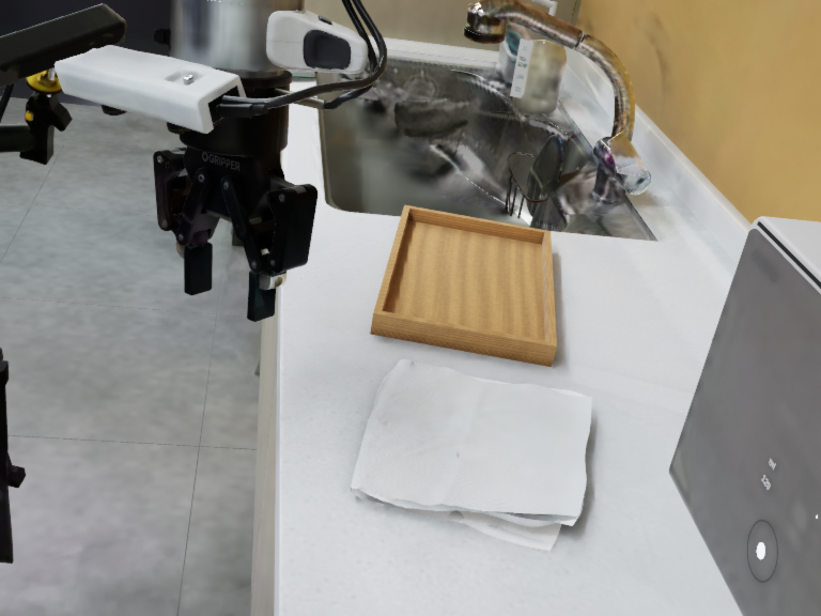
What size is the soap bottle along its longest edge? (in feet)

About 0.4 ft

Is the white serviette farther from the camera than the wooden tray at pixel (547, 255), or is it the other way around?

The wooden tray

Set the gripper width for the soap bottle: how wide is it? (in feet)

About 0.3 ft

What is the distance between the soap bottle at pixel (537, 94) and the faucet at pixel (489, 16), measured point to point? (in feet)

About 1.5 ft

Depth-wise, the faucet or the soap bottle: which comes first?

The faucet

